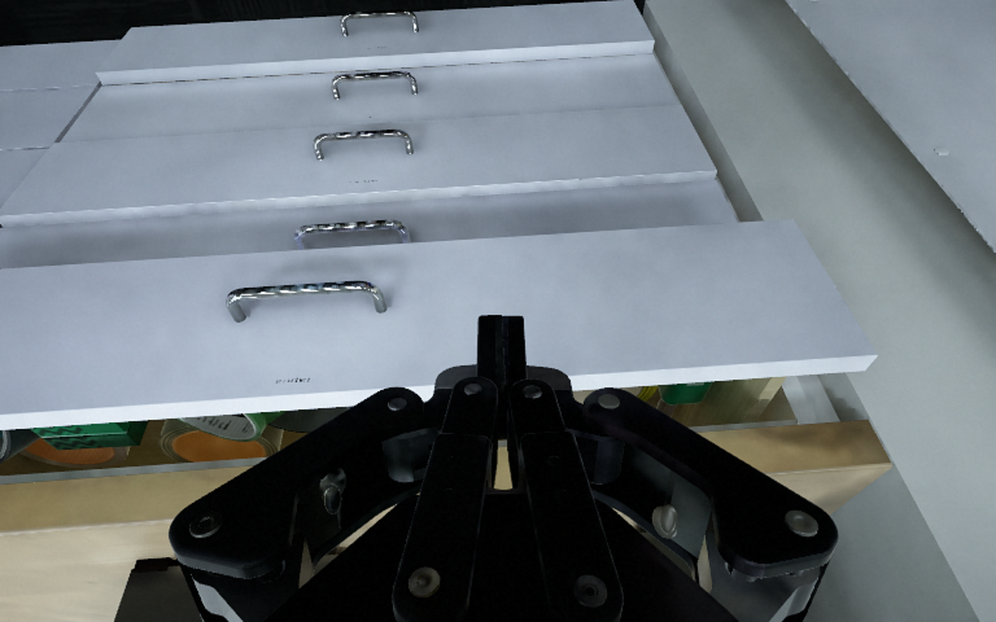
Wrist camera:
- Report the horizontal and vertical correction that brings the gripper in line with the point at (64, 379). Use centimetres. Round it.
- Left by 29 cm, down by 12 cm
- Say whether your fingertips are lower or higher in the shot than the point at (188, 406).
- Higher
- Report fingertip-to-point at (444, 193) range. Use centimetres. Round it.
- 43 cm
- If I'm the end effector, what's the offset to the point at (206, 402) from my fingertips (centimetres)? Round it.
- Left by 19 cm, down by 12 cm, forward by 12 cm
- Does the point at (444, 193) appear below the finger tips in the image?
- No
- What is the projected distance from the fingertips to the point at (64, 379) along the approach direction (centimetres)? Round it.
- 14 cm
